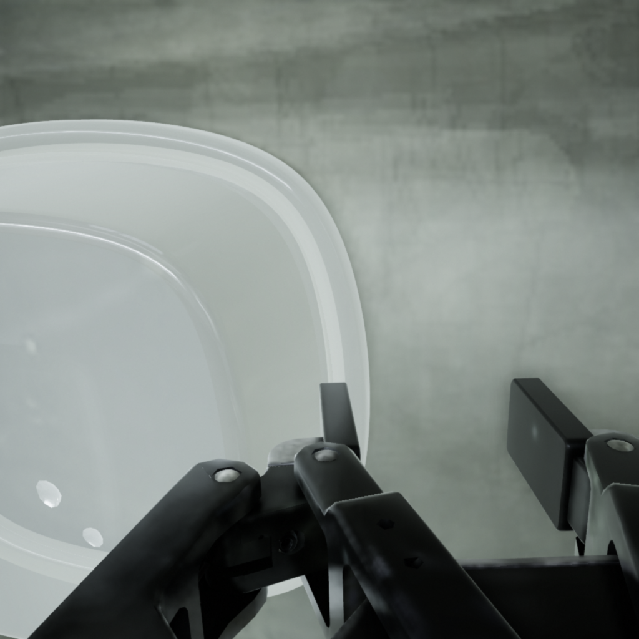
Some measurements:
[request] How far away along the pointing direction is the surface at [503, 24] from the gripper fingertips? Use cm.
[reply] Approx. 1.9cm.
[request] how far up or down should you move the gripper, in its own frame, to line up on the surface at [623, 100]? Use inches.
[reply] Up by 3.1in.
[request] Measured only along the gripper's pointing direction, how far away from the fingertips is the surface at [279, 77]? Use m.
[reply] Approx. 0.038m.
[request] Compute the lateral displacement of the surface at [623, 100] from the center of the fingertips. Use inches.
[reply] Right by 1.9in.
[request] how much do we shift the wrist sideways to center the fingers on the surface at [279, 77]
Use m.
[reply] Left by 0.039m.
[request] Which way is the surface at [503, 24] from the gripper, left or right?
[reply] Right.
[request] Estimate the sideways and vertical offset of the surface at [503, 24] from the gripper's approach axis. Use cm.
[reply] Right by 1.9cm / up by 9.8cm.
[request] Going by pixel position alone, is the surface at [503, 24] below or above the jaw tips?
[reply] Above.
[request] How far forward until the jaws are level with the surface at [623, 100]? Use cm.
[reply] Approx. 1.0cm.
